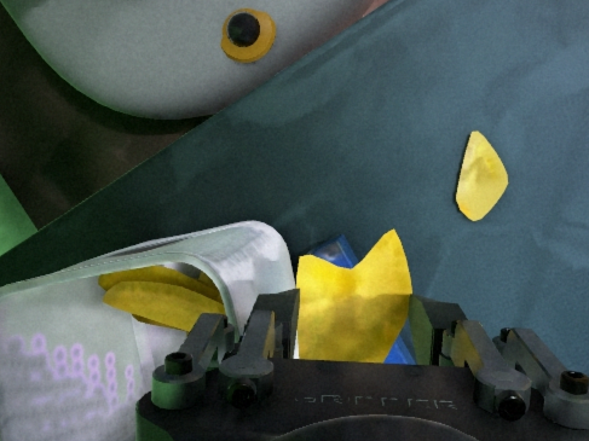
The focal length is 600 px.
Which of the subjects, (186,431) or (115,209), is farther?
(115,209)

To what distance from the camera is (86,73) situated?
2.679 ft

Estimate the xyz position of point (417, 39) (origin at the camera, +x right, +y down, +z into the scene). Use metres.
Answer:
(0.073, -0.107, 0.352)

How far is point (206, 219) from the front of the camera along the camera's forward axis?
39.6 centimetres

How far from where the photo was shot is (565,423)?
4.40 inches

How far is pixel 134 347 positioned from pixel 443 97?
0.836ft

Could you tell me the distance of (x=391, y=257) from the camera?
0.226 m

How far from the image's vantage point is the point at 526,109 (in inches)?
13.64

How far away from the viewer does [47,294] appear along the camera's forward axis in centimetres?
33.1

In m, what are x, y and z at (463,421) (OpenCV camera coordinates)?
(0.033, 0.039, 0.115)

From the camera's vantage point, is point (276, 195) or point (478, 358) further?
point (276, 195)

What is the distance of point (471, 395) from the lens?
125 millimetres

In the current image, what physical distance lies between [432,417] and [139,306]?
28.2 centimetres

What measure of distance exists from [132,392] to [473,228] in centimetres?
24.0

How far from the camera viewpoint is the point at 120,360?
1.277ft

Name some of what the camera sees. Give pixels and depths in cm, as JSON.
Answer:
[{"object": "flat yellow slice", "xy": [485, 163], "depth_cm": 35.3}]

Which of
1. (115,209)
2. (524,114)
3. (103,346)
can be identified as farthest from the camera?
(115,209)

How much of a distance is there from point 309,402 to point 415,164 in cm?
26.3
